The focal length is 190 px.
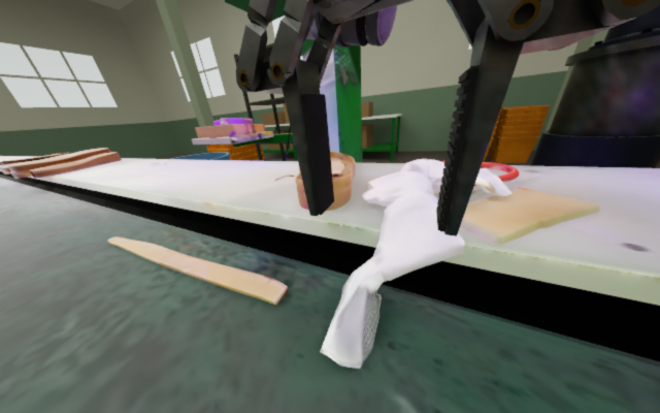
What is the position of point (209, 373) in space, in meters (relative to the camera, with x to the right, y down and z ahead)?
(-0.078, 0.108, 0.124)

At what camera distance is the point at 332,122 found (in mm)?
519

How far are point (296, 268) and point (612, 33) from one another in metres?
0.72

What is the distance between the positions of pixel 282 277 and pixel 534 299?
0.21 m

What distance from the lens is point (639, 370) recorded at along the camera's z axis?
10.8 centimetres

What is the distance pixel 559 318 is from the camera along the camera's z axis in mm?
140

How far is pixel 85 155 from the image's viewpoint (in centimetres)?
73.3

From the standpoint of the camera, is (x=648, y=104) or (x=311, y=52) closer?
(x=311, y=52)

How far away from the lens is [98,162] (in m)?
0.70

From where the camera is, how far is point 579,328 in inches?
5.23

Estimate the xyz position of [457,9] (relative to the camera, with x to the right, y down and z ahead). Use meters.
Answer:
(0.047, -0.073, 0.071)

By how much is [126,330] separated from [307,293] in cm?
14.9

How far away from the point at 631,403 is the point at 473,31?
0.19 m

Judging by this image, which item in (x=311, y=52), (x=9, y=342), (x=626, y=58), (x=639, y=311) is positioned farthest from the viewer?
(x=626, y=58)

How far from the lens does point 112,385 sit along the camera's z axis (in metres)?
0.12

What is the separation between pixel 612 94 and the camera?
0.36 m

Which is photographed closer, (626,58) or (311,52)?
(311,52)

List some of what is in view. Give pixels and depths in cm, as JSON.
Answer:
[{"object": "white cloth", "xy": [403, 202], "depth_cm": 17.4}, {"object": "flat tan slab", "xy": [519, 222], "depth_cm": 15.1}, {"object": "red-handled scissors", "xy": [503, 167], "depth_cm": 27.4}, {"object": "wooden stick", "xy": [268, 285], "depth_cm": 17.9}]
